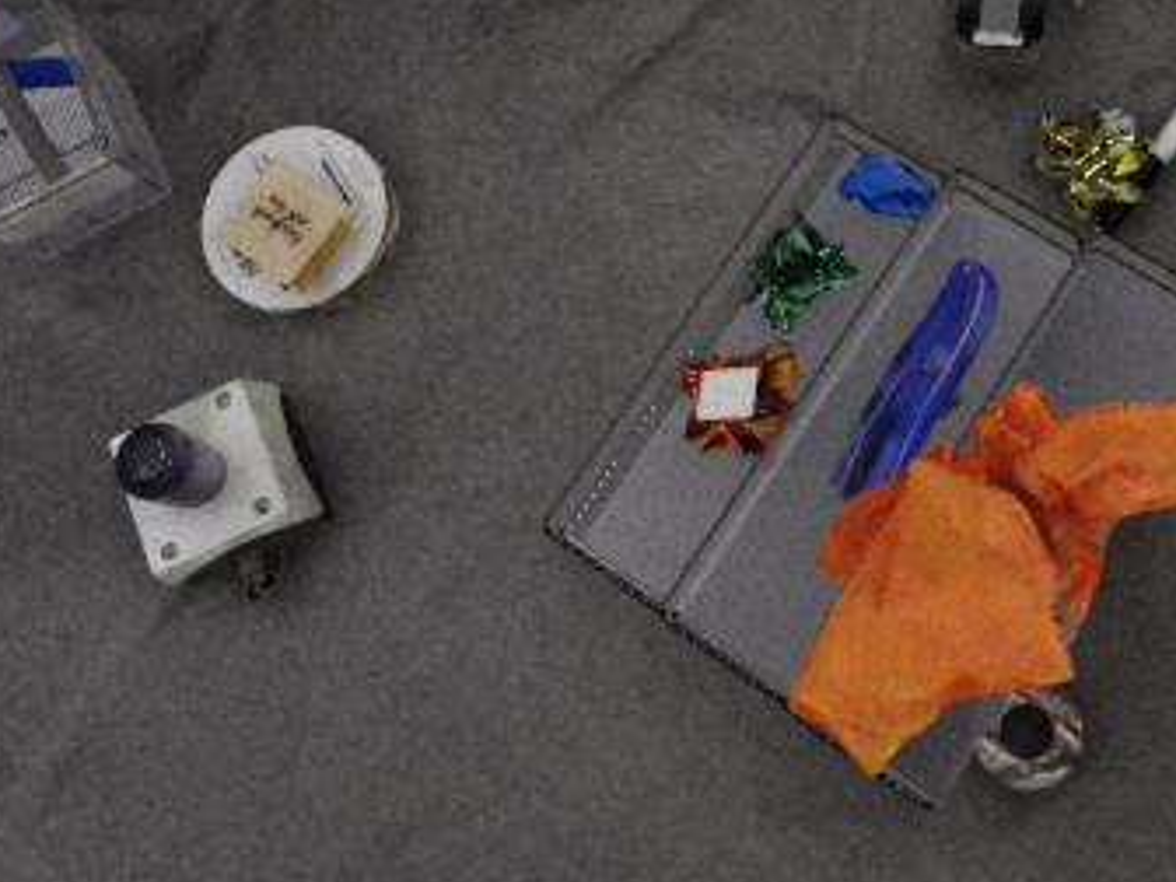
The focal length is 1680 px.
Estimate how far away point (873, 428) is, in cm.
78.6
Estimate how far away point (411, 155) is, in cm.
90.8
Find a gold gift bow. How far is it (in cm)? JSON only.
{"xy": [1076, 159], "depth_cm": 84.9}
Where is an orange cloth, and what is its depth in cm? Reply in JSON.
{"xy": [974, 561], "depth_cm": 69.3}
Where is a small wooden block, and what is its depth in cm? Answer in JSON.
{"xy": [292, 246], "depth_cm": 85.1}
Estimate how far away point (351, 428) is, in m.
0.87
